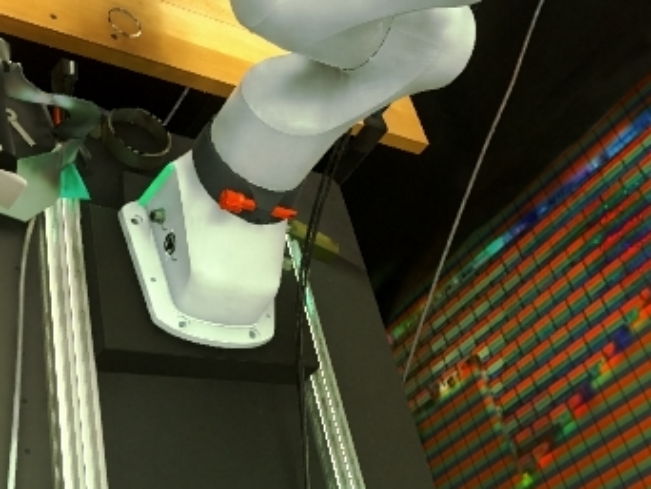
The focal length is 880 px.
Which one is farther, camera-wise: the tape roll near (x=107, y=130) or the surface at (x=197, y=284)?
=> the tape roll near (x=107, y=130)
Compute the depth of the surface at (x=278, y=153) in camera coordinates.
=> around 86.1 cm
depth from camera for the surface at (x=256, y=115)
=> around 84.6 cm
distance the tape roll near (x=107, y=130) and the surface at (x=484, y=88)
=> around 78.1 cm
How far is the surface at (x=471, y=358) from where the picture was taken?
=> around 168.7 cm
